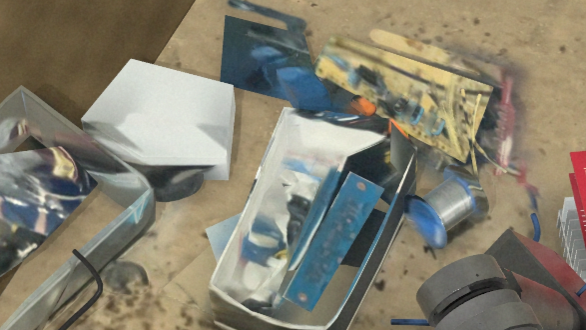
[request] camera to the white box at (150,108) distance pls
Measure in centimeters. Round it. Just the number.
[reply] 131
[request] Measure the straight-line distance from the white box at (150,108) to the grey tub at (5,122). Measure in centimeters. Round it. Just the number.
[reply] 12
[request] depth from camera for the small blue circuit board at (312,277)
Measure in centimeters. Round it. Just the number.
[reply] 118
[request] How far does the camera sit from the yellow circuit board at (417,106) (centimeters)? Round it. Just the number.
[reply] 130
[request] I'd like to know the distance between the small blue circuit board at (312,277) and the point at (328,141). Measure in centimeters. Round it. Just the number.
[reply] 15
[request] What's the depth of the point at (272,162) in this frame (centimeters)? Round it. Just the number.
[reply] 126
